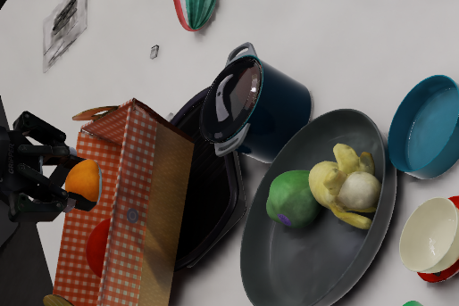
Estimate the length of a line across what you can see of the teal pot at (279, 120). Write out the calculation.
Physical size: about 11.6 cm
Opposite edges: (258, 160), (271, 65)
Size in pixels = sqrt((271 - 258)^2 + (160 - 65)^2) = 96 px
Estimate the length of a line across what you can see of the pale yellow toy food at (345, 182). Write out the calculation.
Physical size: about 7.2 cm
Opposite edges: (334, 215), (356, 153)
Size in pixels = sqrt((356 - 334)^2 + (215 - 153)^2) = 66 px
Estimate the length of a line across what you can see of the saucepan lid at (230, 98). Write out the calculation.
Physical size: about 11.3 cm
Opposite edges: (209, 142), (251, 58)
Size in pixels = sqrt((251 - 209)^2 + (142 - 58)^2) = 94 px
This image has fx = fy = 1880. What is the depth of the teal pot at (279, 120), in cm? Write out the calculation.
Distance from the camera = focal length * physical size / size in pixels = 1880 * 11.6 / 96 = 227.2 cm
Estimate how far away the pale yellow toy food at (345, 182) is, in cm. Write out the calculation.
Distance from the camera = focal length * physical size / size in pixels = 1880 * 7.2 / 66 = 205.1 cm
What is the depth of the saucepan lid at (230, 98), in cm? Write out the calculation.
Distance from the camera = focal length * physical size / size in pixels = 1880 * 11.3 / 94 = 226.0 cm
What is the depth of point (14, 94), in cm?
296.9
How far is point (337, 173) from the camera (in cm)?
199.1
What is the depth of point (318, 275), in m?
2.085
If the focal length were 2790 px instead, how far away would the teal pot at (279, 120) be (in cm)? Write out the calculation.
Distance from the camera = focal length * physical size / size in pixels = 2790 * 11.6 / 96 = 337.1 cm
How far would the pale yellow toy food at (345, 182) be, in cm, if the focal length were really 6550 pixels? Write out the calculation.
Distance from the camera = focal length * physical size / size in pixels = 6550 * 7.2 / 66 = 714.5 cm
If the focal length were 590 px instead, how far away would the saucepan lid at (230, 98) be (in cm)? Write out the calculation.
Distance from the camera = focal length * physical size / size in pixels = 590 * 11.3 / 94 = 70.9 cm
